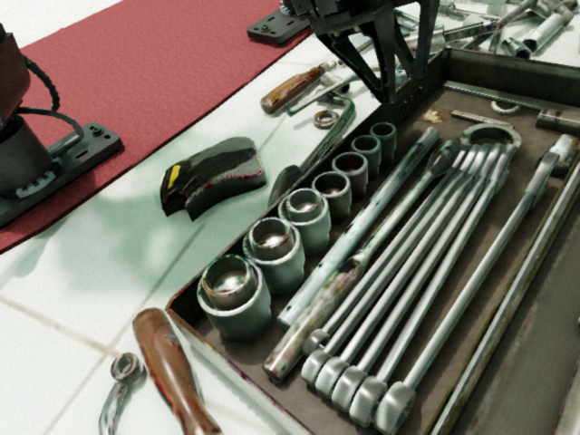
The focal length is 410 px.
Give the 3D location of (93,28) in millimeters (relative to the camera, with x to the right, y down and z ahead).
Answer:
(-368, -354, 772)

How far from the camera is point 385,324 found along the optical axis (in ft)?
0.857

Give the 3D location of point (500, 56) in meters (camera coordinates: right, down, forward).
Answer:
(0.212, -0.162, 0.414)

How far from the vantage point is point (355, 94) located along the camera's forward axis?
491 mm

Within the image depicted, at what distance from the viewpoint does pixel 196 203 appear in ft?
1.248

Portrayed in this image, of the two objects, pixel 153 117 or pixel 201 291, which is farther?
pixel 153 117

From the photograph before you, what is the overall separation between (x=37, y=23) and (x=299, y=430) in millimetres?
1003

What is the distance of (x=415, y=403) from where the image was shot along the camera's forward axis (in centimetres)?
24.6

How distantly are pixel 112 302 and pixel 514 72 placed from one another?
437 mm

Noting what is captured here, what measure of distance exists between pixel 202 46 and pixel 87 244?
384 millimetres

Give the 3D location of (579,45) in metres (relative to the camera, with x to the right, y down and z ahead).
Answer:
(0.328, -0.195, 0.466)

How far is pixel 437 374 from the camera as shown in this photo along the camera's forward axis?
0.255 m

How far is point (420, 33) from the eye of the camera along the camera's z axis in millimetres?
318

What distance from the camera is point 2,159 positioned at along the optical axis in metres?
0.391

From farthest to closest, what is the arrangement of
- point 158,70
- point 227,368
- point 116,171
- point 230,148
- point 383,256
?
point 158,70 > point 116,171 > point 230,148 > point 383,256 > point 227,368

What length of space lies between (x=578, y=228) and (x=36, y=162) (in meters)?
0.476

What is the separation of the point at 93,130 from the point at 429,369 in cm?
43.1

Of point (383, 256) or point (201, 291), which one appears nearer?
point (201, 291)

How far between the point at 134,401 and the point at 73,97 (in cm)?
47.4

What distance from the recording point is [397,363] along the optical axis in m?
0.263

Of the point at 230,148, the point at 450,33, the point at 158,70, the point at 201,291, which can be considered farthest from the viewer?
the point at 158,70

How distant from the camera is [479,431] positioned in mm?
208
